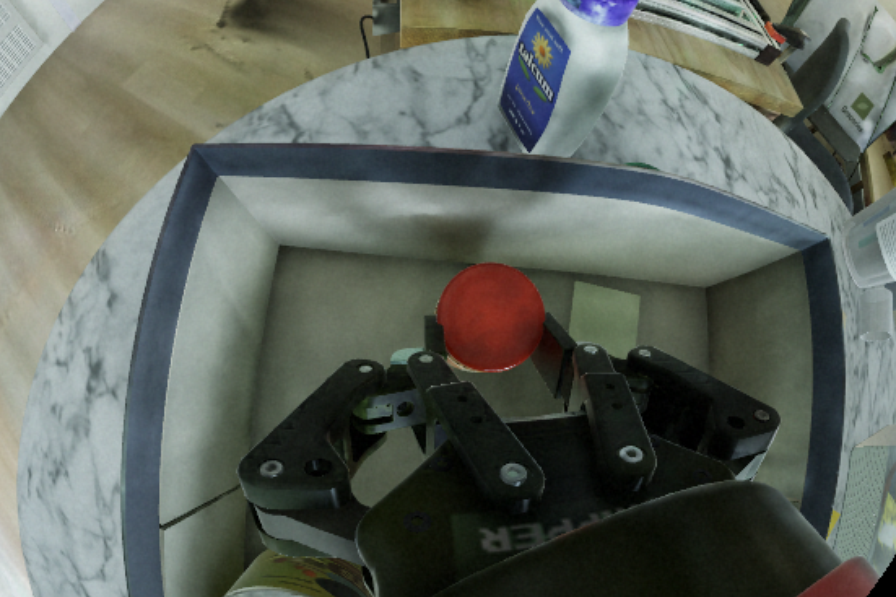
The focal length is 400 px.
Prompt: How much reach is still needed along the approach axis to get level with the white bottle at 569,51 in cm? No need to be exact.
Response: 3 centimeters

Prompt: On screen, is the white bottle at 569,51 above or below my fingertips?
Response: above

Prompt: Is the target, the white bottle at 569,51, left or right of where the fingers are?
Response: right

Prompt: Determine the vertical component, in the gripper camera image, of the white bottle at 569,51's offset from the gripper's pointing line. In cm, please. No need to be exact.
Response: 13 centimeters up

